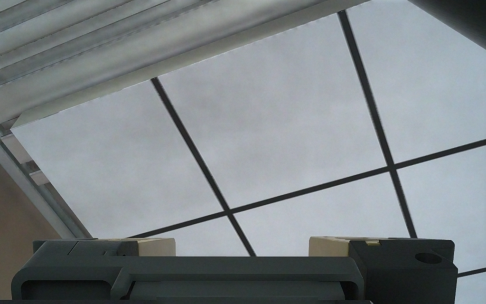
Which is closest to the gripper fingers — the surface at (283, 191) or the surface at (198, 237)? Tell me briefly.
I'd say the surface at (283, 191).
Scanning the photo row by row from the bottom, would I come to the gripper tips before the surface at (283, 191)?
Yes.
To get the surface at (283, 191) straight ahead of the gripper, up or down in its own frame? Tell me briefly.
You'd move down.
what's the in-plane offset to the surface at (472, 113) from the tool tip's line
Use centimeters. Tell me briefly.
11.8 cm right and 3.5 cm up, roughly.
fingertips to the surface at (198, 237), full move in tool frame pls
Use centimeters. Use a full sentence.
Move the gripper 2.9 cm left, 5.2 cm down and 13.9 cm forward.
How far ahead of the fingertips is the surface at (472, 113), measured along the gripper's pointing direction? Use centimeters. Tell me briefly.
Looks like 9.5 cm.
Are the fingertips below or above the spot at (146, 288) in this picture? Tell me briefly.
The fingertips appear above the spot at (146, 288) in the picture.
